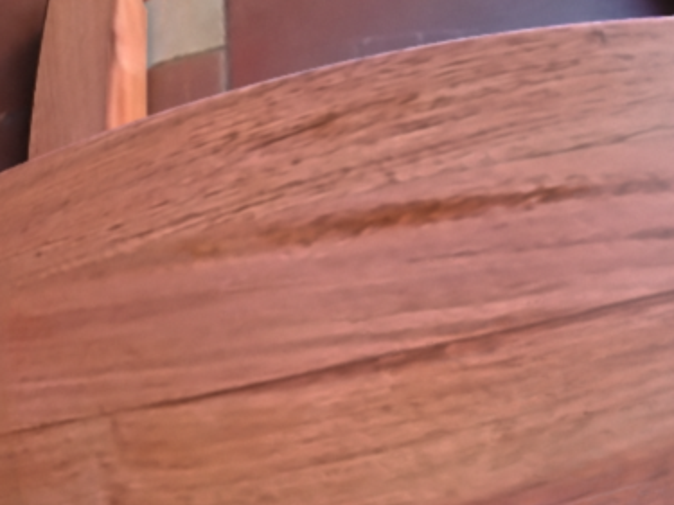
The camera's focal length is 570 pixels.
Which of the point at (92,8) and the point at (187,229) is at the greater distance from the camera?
the point at (92,8)
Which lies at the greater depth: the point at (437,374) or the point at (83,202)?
the point at (83,202)
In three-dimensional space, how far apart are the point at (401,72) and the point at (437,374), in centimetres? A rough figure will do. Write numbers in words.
eleven centimetres
